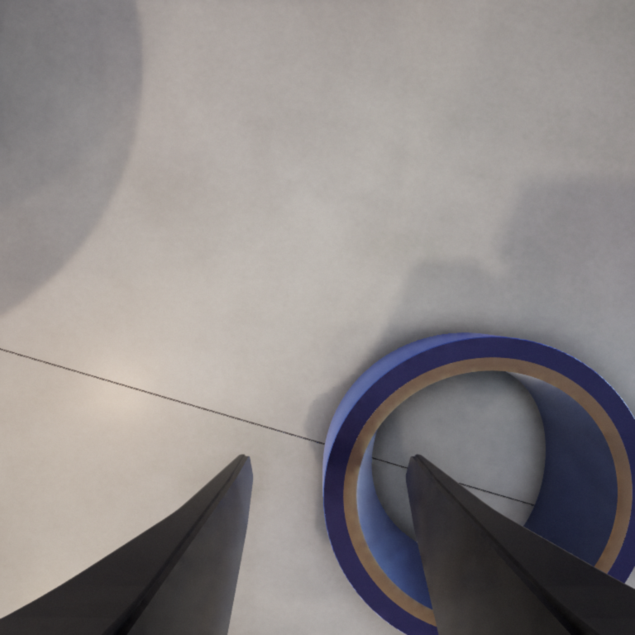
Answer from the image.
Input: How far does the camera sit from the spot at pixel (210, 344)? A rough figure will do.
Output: Close to 15 centimeters.
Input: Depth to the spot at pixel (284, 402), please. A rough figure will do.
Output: I'd estimate 15 centimeters.
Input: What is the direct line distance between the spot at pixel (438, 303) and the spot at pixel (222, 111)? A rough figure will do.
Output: The distance is about 10 centimeters.
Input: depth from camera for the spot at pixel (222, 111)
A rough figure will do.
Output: I'd estimate 15 centimeters.
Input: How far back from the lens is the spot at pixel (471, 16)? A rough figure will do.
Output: Its depth is about 15 centimeters.
